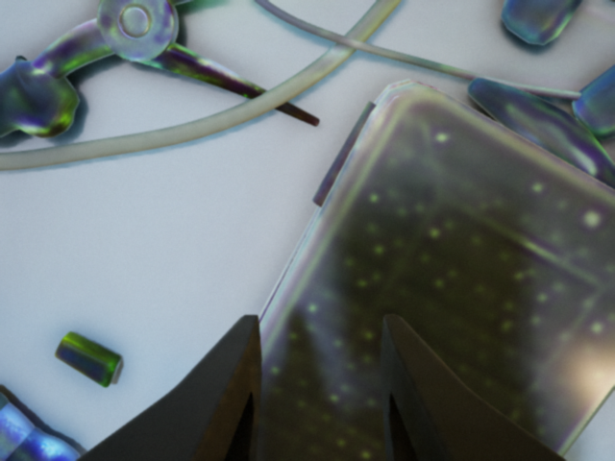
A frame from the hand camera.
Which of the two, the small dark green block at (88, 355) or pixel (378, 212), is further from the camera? the small dark green block at (88, 355)
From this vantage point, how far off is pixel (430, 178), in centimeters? 14.4 cm
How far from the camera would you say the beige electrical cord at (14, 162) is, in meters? 0.172 m
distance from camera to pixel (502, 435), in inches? 2.6 in
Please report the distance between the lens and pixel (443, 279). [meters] 0.151 m
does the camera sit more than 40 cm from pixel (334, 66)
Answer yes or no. no
